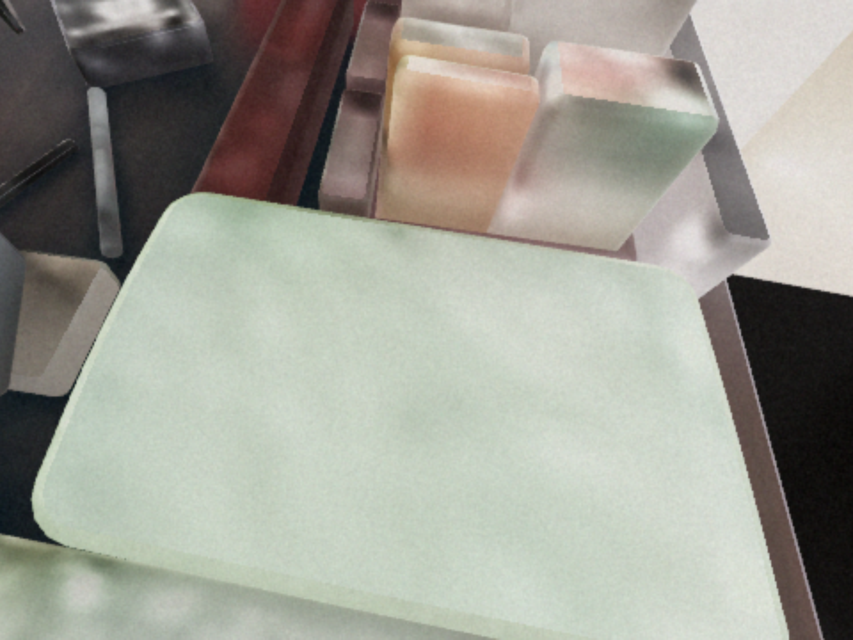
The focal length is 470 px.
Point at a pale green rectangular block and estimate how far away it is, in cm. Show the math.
Location: (338, 422)
Edge pixels: (82, 371), (749, 480)
Apparent size = sqrt((749 - 82)^2 + (480 - 371)^2) = 676 px
Physical size: about 13.7 cm
Depth = focal length * physical size / apparent size = 470 * 13.7 / 676 = 9.5 cm
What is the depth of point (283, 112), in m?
0.163
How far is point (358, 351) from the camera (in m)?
0.102
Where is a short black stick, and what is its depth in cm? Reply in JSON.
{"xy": [57, 152], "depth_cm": 17.3}
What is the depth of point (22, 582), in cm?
7.9
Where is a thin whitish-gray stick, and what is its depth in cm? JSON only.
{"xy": [109, 208], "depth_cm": 16.0}
